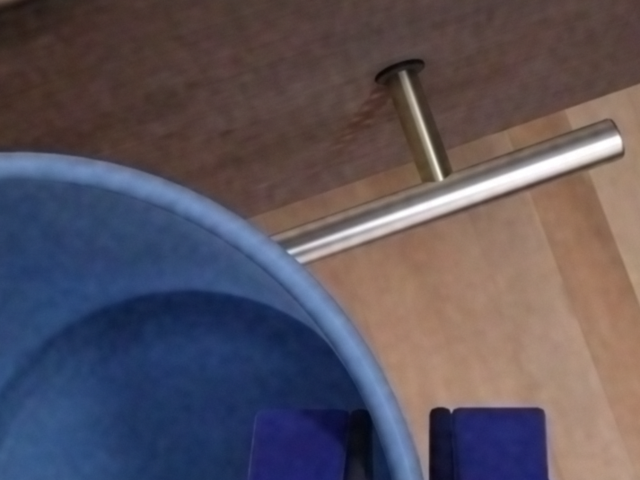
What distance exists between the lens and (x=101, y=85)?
0.231 meters

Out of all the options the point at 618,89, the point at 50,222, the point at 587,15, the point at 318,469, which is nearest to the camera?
the point at 318,469

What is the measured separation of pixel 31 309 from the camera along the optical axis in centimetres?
18.5

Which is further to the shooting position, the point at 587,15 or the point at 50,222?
the point at 587,15

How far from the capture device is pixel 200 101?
0.258 m

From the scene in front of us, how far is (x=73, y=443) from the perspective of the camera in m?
0.212

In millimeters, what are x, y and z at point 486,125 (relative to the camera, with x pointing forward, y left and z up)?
(365, -51, 35)

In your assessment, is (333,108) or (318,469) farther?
(333,108)

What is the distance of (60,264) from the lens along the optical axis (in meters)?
0.164

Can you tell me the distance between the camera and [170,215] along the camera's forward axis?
11.8cm

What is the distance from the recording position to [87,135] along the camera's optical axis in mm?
256

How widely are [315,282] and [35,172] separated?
0.028 meters

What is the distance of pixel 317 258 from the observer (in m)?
0.274

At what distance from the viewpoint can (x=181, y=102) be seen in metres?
0.255

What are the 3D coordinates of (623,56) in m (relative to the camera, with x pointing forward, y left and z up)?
(0.338, -0.086, 0.052)

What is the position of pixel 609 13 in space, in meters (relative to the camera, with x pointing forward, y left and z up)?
(0.291, -0.071, 0.056)

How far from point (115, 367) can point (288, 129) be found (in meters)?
0.103

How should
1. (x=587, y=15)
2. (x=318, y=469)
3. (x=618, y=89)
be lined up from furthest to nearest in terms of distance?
(x=618, y=89)
(x=587, y=15)
(x=318, y=469)

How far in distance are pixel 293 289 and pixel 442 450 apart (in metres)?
0.022

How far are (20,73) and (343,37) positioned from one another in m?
0.067

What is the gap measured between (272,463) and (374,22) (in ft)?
0.477

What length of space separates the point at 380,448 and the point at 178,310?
0.139 ft
